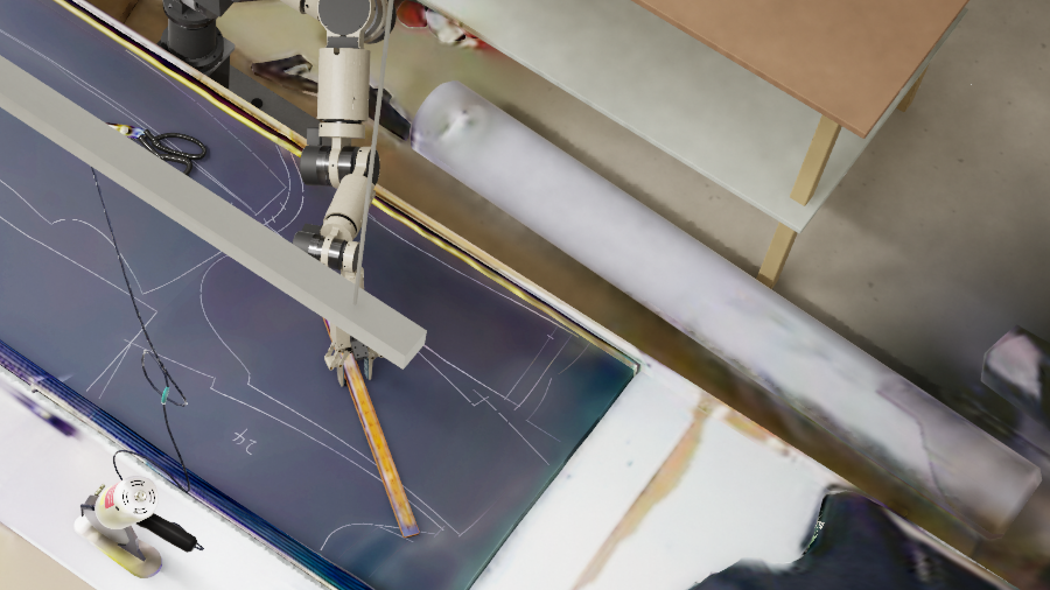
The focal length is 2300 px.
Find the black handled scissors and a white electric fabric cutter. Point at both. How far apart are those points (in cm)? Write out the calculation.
Black handled scissors: at (132, 131), depth ≈ 466.4 cm
White electric fabric cutter: at (138, 494), depth ≈ 403.5 cm
Offset in the image plane ≈ 72.1 cm
Depth offset = 466.4 - 403.5 = 62.9 cm
Straight-line distance = √(offset in the image plane² + depth offset²) = √(72.1² + 62.9²) = 95.7 cm
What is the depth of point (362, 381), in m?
4.434
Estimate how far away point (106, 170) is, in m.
3.148
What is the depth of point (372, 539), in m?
4.278
